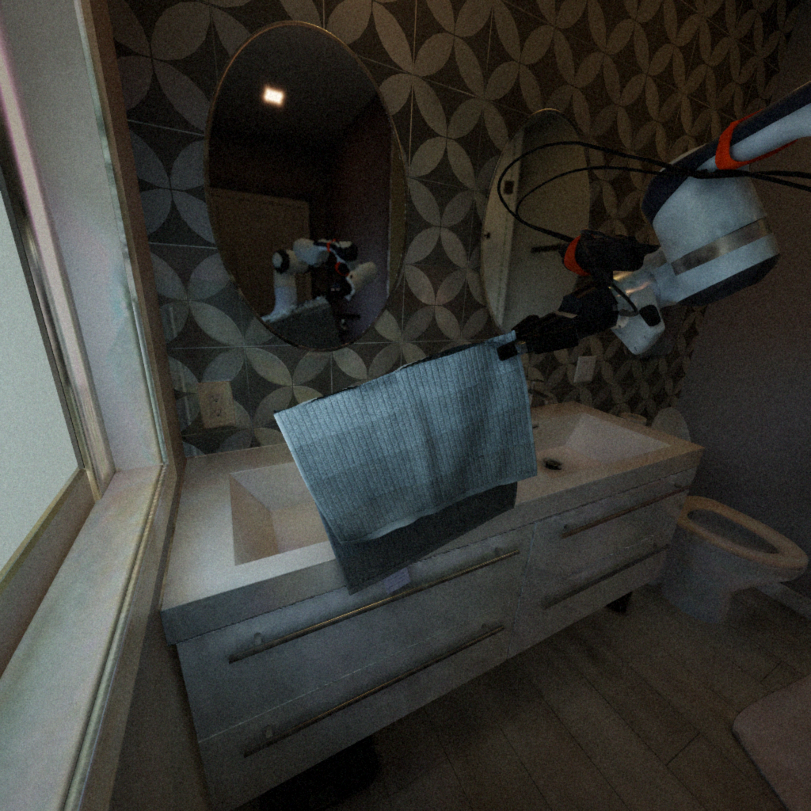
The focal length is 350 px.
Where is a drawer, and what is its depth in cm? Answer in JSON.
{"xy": [454, 595], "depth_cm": 80.7}
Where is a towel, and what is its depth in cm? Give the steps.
Pixel: (435, 484)
Endpoints: (316, 507), (532, 431)
Apparent size = √((532 − 316)² + (507 − 431)²) = 229 px
True size ≈ 37.4 cm
Depth = focal length × true size / apparent size = 350 × 37.4 / 229 = 57.2 cm
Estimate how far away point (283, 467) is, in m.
0.923
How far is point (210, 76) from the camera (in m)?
0.722
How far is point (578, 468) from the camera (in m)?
1.249
